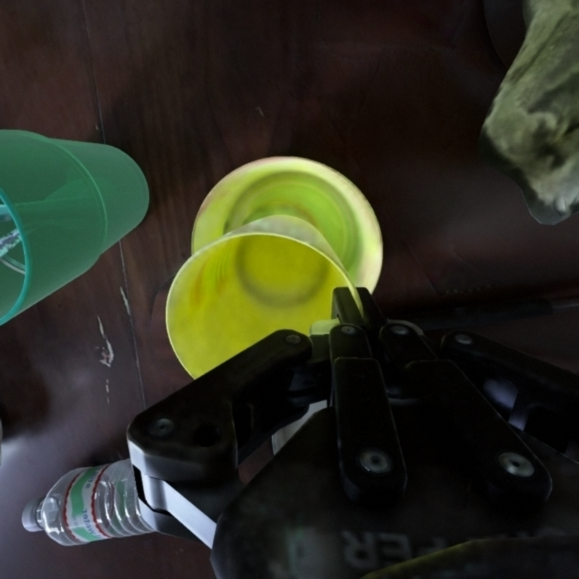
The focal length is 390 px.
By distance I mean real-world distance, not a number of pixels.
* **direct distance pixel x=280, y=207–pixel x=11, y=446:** 37 cm
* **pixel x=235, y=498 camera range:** 7 cm
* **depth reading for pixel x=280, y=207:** 28 cm
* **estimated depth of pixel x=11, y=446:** 40 cm
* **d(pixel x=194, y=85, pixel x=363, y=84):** 11 cm
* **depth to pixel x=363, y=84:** 25 cm
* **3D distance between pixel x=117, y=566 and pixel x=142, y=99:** 50 cm
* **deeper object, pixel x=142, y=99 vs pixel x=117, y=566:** pixel x=117, y=566
